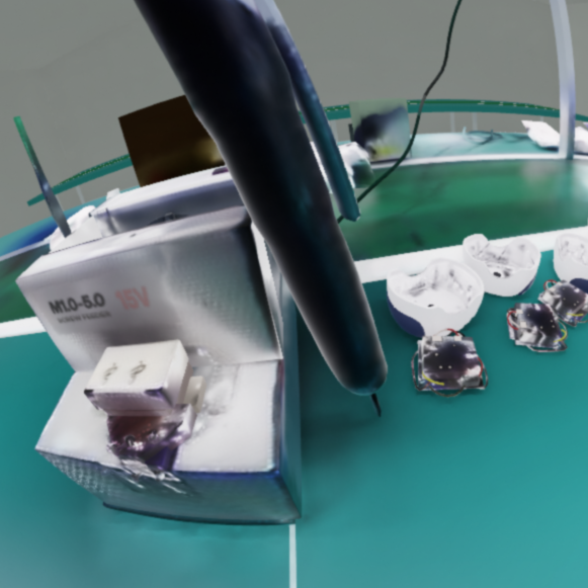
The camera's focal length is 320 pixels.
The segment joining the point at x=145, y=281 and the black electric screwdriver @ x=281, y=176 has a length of 7 centimeters.
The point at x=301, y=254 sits 11 centimeters from the camera.
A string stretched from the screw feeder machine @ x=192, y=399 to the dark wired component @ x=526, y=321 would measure 27 centimeters.
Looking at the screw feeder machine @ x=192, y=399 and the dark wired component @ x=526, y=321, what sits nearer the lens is the screw feeder machine.
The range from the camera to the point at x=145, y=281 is 13 centimeters.
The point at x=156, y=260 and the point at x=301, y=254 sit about 6 centimeters from each other.
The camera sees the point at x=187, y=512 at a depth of 15 centimeters.
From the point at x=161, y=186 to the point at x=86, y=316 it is 11 centimeters.
